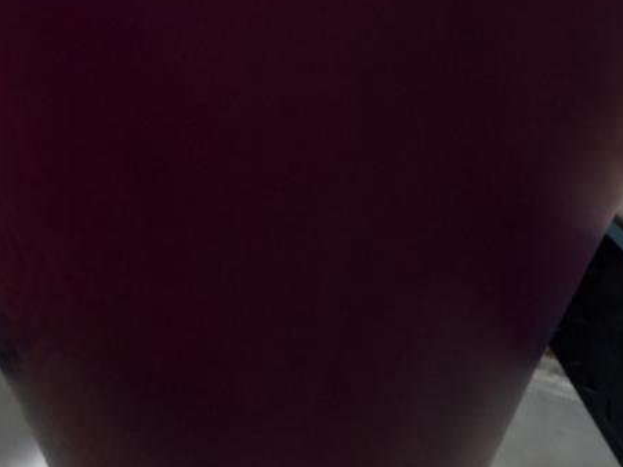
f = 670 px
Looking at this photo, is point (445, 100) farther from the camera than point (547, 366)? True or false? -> false
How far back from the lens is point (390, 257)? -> 4.1 centimeters
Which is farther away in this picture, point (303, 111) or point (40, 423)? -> point (40, 423)
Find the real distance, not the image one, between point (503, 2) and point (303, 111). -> 1.1 centimeters
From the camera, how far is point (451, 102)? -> 3.5 centimeters
